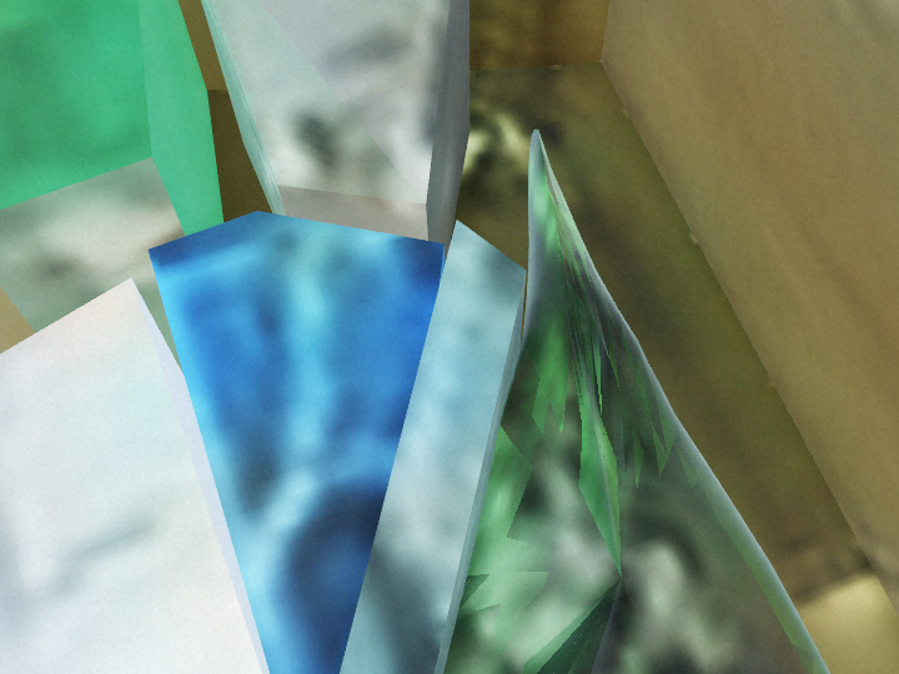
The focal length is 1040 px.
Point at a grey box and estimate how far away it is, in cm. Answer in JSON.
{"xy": [304, 18], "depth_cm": 23.5}
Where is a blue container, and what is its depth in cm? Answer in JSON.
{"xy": [406, 593], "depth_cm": 15.8}
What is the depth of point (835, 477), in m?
0.272
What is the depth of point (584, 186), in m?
0.318
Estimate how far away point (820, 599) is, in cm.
26.2
